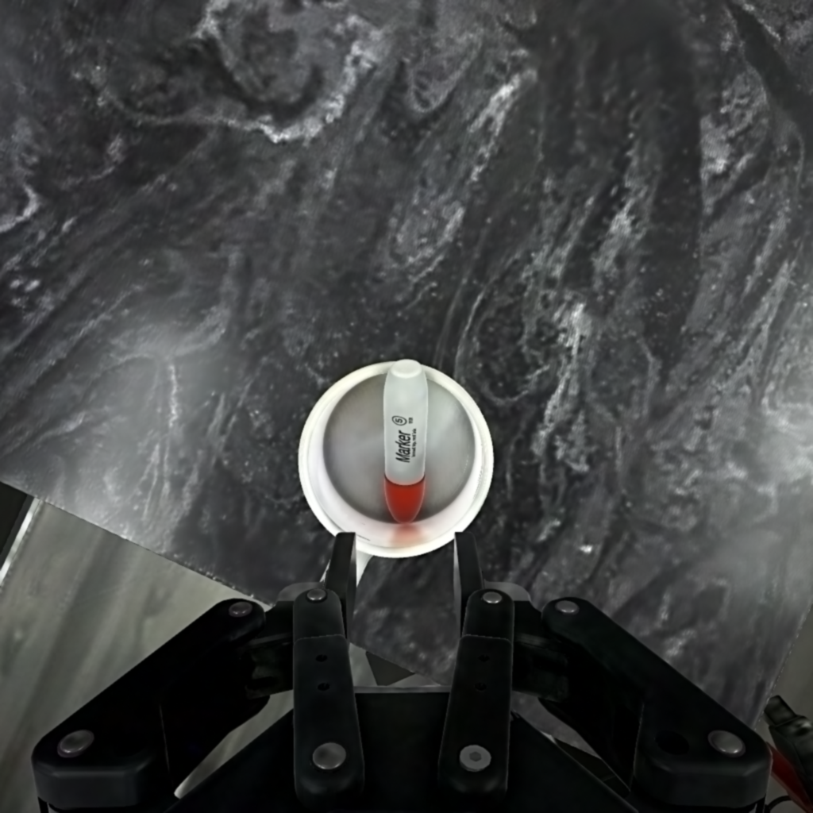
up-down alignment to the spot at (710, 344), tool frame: 1.4 inches up
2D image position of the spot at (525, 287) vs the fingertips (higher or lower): Higher
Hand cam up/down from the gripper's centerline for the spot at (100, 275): Up
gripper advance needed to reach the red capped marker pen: 3.7 inches
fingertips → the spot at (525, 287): 9.2 inches
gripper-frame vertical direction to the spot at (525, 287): Up
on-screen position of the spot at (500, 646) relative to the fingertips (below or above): Below
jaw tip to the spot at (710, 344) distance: 10.9 inches
